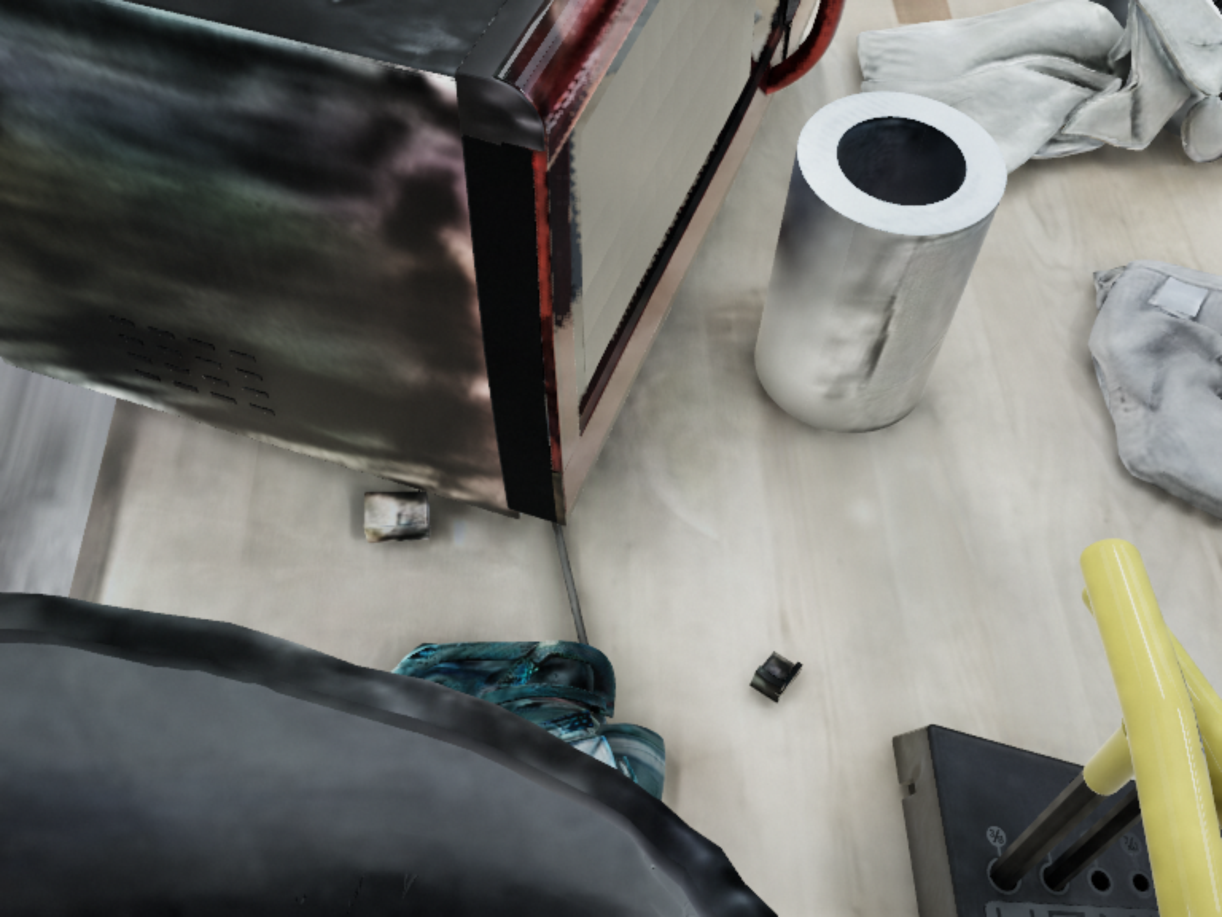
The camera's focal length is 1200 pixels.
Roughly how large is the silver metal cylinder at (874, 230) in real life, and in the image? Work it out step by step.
Real size ≈ 18.1 cm
Opposite edges: (799, 420), (927, 98)
Apparent size = √((927 - 799)² + (420 - 98)²) = 347 px
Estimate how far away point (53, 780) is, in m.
0.326
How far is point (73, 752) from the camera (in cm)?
31.0
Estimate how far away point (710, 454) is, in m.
0.662
